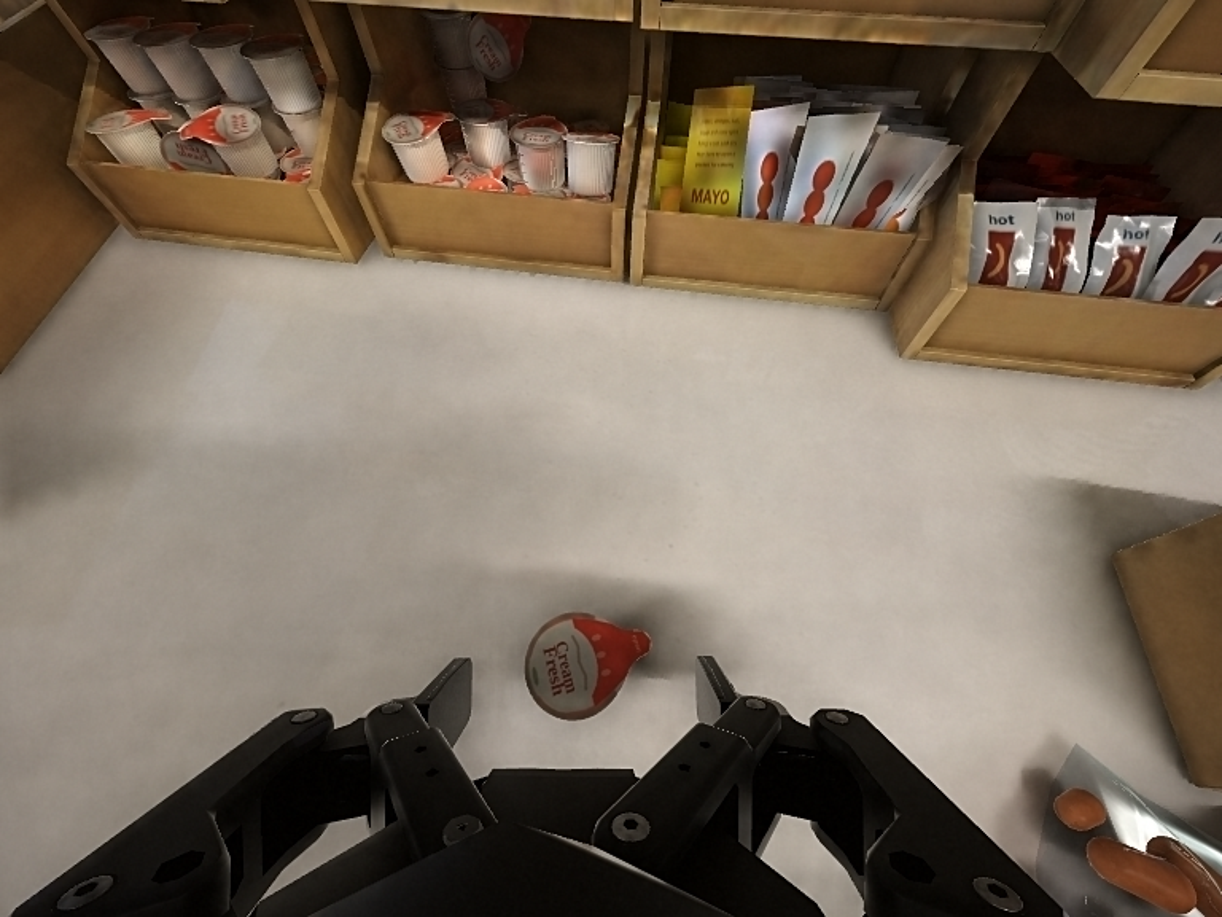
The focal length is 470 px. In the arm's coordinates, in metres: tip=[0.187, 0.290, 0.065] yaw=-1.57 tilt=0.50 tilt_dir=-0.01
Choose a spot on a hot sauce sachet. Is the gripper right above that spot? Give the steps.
Hot sauce sachet: at (1130, 258)
Going straight down, the gripper lands at: (586, 677)
Offset right in the picture ≈ 0.274 m
Offset up in the picture ≈ 0.190 m
Picture right, in the arm's axes = (cos(yaw), sin(yaw)) = (cos(-1.57), sin(-1.57)) = (0.001, -1.000)
Picture up, in the arm's axes = (-sin(yaw), cos(yaw)) = (1.000, 0.001)
Move = offset right × picture right + offset up × picture up = 0.274 × (0.001, -1.000) + 0.190 × (1.000, 0.001) = (0.190, -0.274) m
New position = tip + move = (0.187, 0.290) + (0.190, -0.274) = (0.377, 0.016) m
Distance to move = √(0.190² + (-0.274)²) = 0.333 m
Lined up (within 0.02 m)? 0.333 ≥ 0.02, so no
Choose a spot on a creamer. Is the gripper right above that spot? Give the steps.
Creamer: at (284, 50)
Going straight down, the gripper lands at: (586, 677)
Offset right in the picture ≈ -0.181 m
Offset up in the picture ≈ 0.319 m
Picture right, in the arm's axes = (cos(yaw), sin(yaw)) = (cos(-1.57), sin(-1.57)) = (0.001, -1.000)
Picture up, in the arm's axes = (-sin(yaw), cos(yaw)) = (1.000, 0.001)
Move = offset right × picture right + offset up × picture up = -0.181 × (0.001, -1.000) + 0.319 × (1.000, 0.001) = (0.319, 0.181) m
New position = tip + move = (0.187, 0.290) + (0.319, 0.181) = (0.506, 0.471) m
Distance to move = √(0.319² + 0.181²) = 0.367 m
Lined up (within 0.02 m)? 0.367 ≥ 0.02, so no
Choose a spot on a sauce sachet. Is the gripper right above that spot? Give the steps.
Sauce sachet: at (704, 195)
Going straight down, the gripper lands at: (586, 677)
Offset right in the picture ≈ 0.062 m
Offset up in the picture ≈ 0.245 m
Picture right, in the arm's axes = (cos(yaw), sin(yaw)) = (cos(-1.57), sin(-1.57)) = (0.001, -1.000)
Picture up, in the arm's axes = (-sin(yaw), cos(yaw)) = (1.000, 0.001)
Move = offset right × picture right + offset up × picture up = 0.062 × (0.001, -1.000) + 0.245 × (1.000, 0.001) = (0.245, -0.062) m
New position = tip + move = (0.187, 0.290) + (0.245, -0.062) = (0.432, 0.228) m
Distance to move = √(0.245² + (-0.062)²) = 0.253 m
Lined up (within 0.02 m)? 0.253 ≥ 0.02, so no
